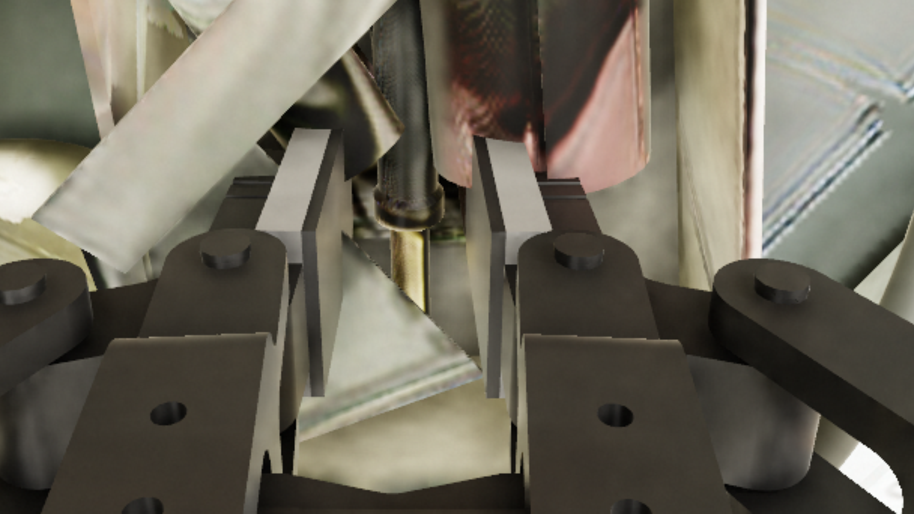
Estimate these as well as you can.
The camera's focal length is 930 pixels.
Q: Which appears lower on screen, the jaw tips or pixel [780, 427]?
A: pixel [780, 427]
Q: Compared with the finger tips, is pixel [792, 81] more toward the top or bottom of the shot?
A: top
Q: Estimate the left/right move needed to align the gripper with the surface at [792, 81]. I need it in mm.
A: 69 to the right
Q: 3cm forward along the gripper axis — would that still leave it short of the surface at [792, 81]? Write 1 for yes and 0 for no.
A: 1
